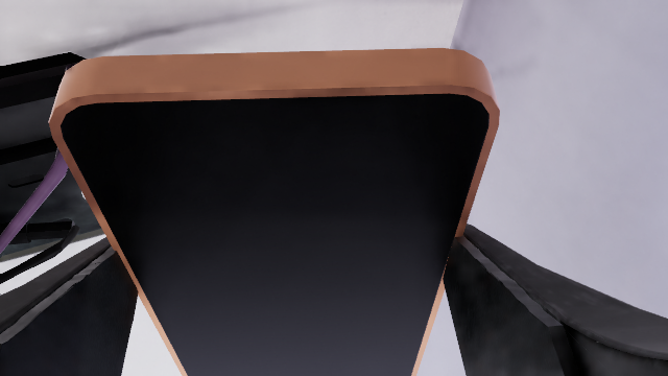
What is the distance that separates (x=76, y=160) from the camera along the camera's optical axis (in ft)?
0.357

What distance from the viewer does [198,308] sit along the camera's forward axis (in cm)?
15.8

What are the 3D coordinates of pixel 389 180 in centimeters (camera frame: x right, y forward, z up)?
(1.1, 11.8, 0.1)

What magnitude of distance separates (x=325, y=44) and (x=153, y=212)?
194 millimetres

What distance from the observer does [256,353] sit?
0.184 metres

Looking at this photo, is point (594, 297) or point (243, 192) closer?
point (594, 297)

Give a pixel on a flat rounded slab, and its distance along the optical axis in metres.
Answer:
(213, 217), 0.125 metres

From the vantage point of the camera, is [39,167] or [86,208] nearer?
[39,167]

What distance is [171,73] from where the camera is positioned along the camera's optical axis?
0.099m

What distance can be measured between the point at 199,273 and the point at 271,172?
0.136ft

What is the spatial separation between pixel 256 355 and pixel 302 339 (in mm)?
17

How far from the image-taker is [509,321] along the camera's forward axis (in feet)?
0.339

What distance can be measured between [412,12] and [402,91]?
0.217 m

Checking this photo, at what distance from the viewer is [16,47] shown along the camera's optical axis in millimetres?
242

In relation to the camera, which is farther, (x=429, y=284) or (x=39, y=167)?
(x=39, y=167)

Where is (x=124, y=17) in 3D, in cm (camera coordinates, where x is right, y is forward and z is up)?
(-8.4, 24.9, 6.8)

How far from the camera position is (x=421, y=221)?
0.130 meters

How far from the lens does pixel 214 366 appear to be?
191mm
